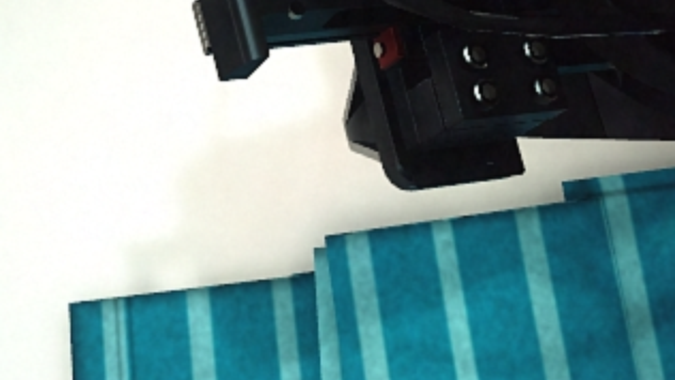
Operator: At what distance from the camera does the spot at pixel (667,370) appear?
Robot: Approximately 15.6 inches
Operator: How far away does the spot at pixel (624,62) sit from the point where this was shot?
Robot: Approximately 9.1 inches
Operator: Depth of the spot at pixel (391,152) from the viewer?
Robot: Approximately 9.6 inches
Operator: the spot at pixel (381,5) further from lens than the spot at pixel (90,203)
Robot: No
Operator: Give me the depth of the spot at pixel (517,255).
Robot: Approximately 16.0 inches
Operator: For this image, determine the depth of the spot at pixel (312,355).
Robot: Approximately 16.1 inches
